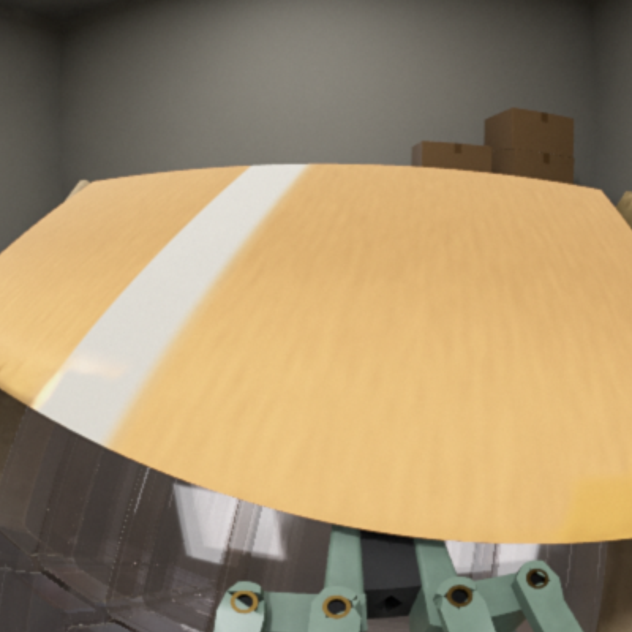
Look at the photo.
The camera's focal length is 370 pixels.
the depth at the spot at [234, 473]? roughly 9.5 cm
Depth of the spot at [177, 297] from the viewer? roughly 15.6 cm
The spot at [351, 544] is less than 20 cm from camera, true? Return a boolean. true
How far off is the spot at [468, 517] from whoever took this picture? roughly 7.9 cm
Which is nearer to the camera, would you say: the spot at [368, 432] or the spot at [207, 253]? the spot at [368, 432]
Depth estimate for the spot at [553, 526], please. roughly 7.1 cm
